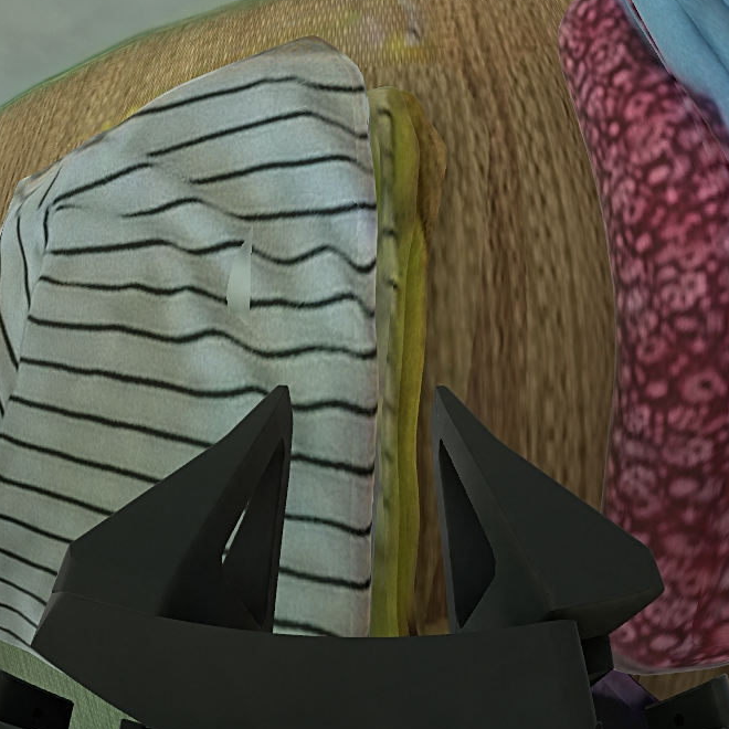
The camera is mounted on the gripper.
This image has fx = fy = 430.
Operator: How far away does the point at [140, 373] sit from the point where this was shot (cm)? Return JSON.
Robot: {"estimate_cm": 16.5}
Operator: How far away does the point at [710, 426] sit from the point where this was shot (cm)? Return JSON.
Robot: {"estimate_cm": 10.0}
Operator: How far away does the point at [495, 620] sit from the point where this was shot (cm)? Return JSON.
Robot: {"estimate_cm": 6.2}
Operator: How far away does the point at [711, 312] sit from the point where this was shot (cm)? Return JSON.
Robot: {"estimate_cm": 10.1}
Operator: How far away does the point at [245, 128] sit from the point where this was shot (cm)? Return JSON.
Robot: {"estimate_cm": 16.5}
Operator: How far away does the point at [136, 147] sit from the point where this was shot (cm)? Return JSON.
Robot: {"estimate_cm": 16.6}
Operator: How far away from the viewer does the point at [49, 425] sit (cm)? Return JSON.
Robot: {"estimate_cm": 15.9}
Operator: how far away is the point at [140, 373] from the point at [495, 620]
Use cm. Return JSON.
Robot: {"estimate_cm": 15.9}
